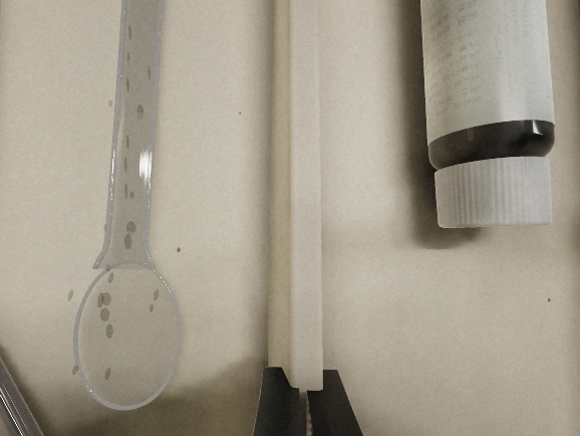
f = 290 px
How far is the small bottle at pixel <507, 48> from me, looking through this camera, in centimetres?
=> around 5.7 cm
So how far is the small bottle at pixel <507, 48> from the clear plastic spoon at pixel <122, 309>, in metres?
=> around 0.104 m
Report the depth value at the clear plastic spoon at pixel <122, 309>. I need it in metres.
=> around 0.074 m
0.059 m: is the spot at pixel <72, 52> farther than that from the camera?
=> yes
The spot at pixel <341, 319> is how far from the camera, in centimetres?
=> around 7.8 cm
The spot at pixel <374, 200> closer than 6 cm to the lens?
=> no
